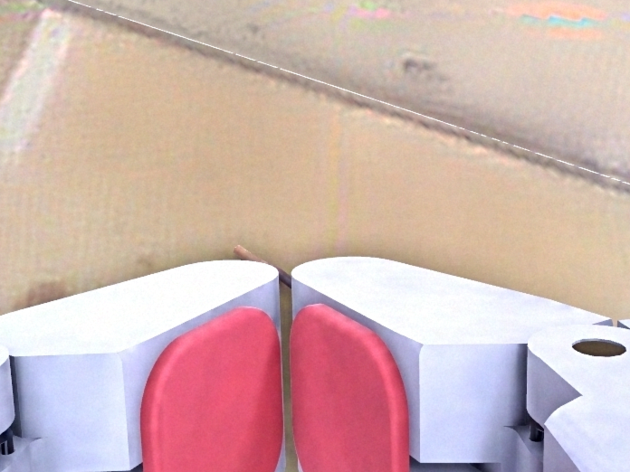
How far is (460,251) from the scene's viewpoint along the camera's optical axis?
169 millimetres

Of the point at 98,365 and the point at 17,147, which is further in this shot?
the point at 17,147

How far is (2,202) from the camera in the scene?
6.77 inches

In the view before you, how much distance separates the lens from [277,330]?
13.7 cm

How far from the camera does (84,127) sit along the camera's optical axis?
0.574ft

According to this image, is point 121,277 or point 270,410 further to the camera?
point 121,277

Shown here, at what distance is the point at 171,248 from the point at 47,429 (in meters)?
0.067

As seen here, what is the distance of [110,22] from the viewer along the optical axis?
7.06 inches

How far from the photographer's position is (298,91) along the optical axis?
6.93 inches

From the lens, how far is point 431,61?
180mm

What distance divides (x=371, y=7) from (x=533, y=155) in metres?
0.048

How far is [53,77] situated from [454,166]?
8.6 centimetres

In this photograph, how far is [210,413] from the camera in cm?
11.8

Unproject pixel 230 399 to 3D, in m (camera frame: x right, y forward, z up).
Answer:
(-0.012, 0.122, -0.023)

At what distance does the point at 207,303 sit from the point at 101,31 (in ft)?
0.272

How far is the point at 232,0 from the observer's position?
0.599 feet

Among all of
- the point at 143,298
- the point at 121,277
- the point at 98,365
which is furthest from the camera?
the point at 121,277

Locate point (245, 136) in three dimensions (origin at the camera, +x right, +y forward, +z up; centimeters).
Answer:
(-1.4, 17.4, 2.1)

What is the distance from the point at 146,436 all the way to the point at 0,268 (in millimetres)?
76

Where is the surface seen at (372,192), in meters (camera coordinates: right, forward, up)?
(0.012, 0.172, 0.009)

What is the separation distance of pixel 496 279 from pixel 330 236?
0.112 ft

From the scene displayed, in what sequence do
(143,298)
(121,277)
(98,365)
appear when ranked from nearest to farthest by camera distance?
(98,365)
(143,298)
(121,277)
